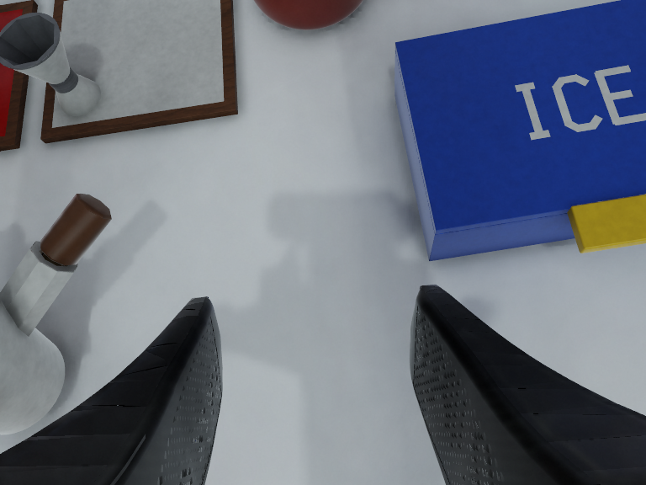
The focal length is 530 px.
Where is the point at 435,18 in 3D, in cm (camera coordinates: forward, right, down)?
(37.4, 7.9, -15.7)

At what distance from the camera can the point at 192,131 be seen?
14.44 inches

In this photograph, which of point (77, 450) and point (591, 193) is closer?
point (77, 450)

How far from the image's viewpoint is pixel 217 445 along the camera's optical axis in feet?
0.971

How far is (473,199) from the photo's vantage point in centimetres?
27.0

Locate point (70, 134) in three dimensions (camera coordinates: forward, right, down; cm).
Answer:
(37.0, -17.6, -7.5)

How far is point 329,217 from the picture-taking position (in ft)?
1.094

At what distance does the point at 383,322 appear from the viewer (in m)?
0.308

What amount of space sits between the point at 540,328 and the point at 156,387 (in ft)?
0.858

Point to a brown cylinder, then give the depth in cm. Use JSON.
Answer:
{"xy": [82, 221], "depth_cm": 24.6}

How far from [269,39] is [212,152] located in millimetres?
97

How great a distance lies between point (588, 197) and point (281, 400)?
0.635ft

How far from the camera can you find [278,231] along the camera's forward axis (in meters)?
0.334

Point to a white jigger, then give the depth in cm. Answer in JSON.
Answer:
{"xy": [21, 50], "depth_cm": 33.8}

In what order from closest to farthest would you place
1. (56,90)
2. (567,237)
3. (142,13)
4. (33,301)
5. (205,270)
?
(33,301) < (567,237) < (205,270) < (56,90) < (142,13)

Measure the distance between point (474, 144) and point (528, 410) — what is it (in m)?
0.228

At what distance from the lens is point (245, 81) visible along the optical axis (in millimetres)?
376

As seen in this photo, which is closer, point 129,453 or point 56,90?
point 129,453

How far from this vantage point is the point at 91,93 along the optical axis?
0.371 meters
